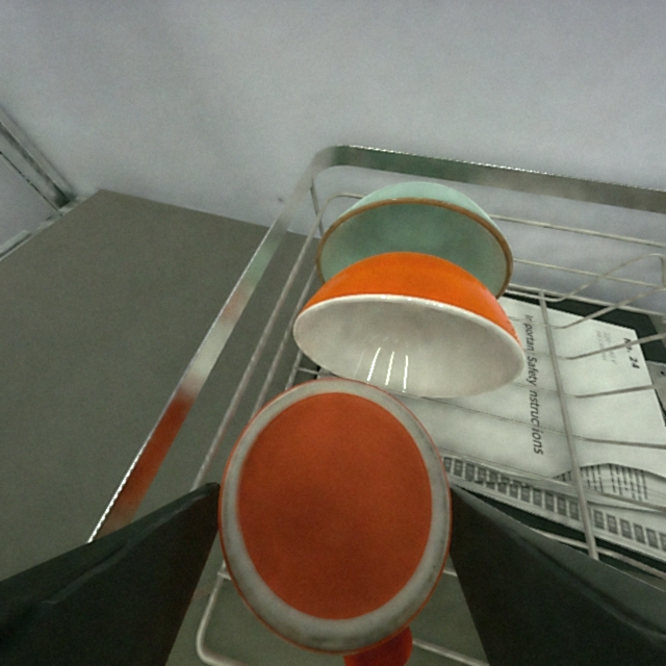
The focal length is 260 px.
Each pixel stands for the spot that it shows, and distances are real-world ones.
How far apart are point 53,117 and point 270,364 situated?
37.3 cm

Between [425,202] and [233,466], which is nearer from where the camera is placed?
[233,466]

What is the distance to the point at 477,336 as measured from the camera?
15.5 centimetres

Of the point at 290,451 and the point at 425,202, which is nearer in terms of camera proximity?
the point at 290,451

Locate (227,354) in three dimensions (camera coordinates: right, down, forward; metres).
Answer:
(-0.095, 0.019, 0.233)

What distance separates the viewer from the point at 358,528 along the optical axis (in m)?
0.06

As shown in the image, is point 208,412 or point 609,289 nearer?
point 208,412

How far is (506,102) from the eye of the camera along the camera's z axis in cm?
17.3

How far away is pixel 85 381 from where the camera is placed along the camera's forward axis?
21.8cm

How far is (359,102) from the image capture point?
0.20 m

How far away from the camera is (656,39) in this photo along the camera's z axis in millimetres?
137

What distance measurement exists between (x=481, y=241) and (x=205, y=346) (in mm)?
169

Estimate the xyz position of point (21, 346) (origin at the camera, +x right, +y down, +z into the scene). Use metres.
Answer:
(-0.280, 0.012, 0.233)

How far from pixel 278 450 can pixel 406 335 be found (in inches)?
5.66

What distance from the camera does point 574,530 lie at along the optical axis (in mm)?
169

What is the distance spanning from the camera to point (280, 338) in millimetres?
242

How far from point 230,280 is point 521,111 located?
27.4cm
